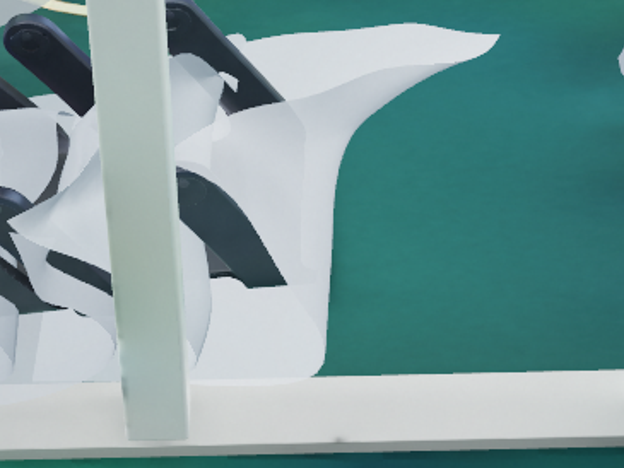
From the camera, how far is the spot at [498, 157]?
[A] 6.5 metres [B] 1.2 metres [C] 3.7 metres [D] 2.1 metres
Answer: D
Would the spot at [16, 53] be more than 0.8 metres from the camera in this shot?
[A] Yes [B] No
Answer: A
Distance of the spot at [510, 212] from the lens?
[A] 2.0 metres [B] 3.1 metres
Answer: A
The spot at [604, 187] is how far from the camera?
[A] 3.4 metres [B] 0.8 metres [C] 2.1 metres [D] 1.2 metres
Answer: C
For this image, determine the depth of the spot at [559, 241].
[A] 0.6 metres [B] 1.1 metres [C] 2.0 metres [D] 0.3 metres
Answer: C
